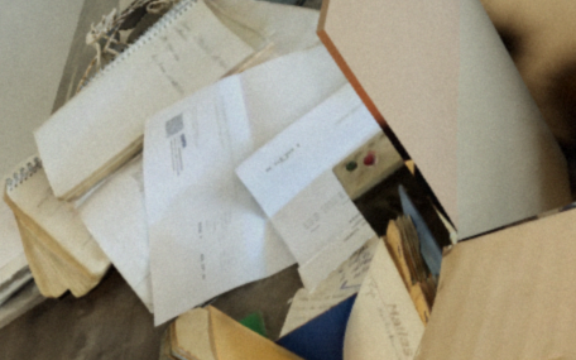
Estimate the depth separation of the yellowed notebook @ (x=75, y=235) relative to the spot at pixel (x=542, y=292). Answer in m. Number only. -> 0.510
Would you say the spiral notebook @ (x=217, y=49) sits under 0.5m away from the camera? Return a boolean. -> false
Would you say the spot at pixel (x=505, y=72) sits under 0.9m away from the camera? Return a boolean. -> true
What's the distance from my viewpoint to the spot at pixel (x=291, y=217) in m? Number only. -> 0.680
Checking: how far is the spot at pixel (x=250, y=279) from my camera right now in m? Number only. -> 0.664
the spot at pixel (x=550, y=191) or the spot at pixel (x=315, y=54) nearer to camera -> spot at pixel (x=550, y=191)
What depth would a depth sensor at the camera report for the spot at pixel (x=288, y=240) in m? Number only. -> 0.667
